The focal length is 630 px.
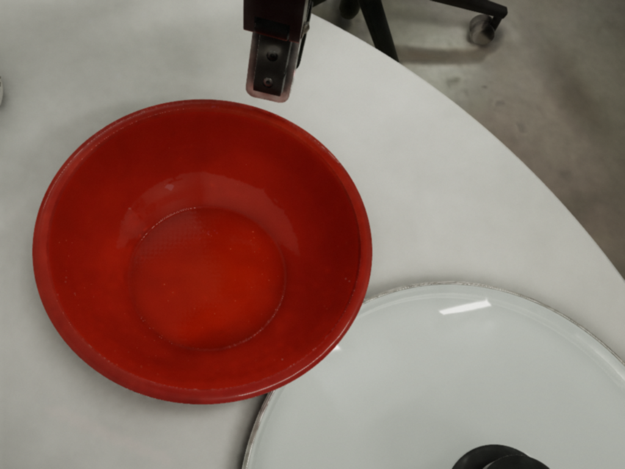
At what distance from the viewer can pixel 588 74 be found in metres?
1.52

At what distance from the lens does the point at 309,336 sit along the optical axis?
0.32 m

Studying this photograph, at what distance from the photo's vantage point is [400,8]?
4.970 feet

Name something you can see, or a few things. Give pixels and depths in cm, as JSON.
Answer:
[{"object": "red bowl", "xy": [203, 276], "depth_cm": 35.2}]

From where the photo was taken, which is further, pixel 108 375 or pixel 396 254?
pixel 396 254

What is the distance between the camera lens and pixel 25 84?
0.39m

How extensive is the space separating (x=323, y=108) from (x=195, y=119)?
107 millimetres

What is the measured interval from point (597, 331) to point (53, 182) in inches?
12.53

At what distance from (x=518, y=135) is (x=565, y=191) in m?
0.16

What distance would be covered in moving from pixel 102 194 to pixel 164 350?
3.51 inches

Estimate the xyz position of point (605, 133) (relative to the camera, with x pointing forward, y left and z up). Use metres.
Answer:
(1.446, -0.674, 0.233)

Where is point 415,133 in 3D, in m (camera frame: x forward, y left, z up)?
(0.422, -0.069, 0.068)

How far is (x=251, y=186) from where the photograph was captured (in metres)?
0.37

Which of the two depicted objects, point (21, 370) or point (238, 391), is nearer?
point (238, 391)

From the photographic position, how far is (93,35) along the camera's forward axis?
415 millimetres

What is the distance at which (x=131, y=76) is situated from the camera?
1.331 feet

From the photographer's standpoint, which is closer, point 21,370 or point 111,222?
point 21,370

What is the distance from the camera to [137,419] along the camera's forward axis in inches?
12.48
